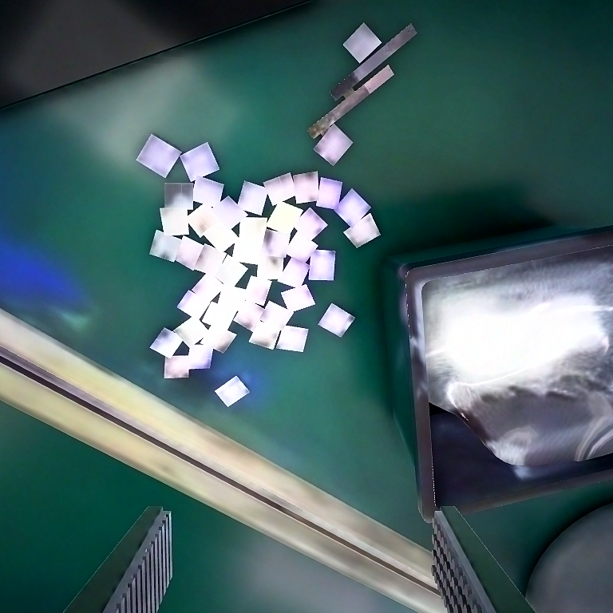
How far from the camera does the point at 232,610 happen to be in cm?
33.9

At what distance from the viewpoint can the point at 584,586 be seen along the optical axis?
349 millimetres

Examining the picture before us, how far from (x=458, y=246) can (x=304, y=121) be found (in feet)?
0.305

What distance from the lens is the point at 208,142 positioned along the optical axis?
0.805 ft

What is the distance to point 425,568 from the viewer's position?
0.350 meters

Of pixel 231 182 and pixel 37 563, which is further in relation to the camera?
pixel 37 563

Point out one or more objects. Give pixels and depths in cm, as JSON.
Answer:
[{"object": "black parts bin", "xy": [475, 471], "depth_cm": 27.4}]

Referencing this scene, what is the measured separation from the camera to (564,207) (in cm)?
28.5

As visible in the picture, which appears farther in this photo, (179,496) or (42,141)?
(179,496)

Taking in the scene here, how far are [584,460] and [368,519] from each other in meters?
0.124

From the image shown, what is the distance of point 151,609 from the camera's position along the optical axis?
0.518ft

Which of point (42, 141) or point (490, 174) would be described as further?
point (490, 174)

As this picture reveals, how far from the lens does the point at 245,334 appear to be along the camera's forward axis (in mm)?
279

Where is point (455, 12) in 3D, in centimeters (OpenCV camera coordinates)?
(6.4, -12.7, 24.5)

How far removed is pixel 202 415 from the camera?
0.290 metres

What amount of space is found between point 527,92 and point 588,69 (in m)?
0.031

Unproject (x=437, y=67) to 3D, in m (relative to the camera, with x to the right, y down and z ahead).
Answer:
(0.058, -0.106, 0.251)

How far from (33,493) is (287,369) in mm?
144
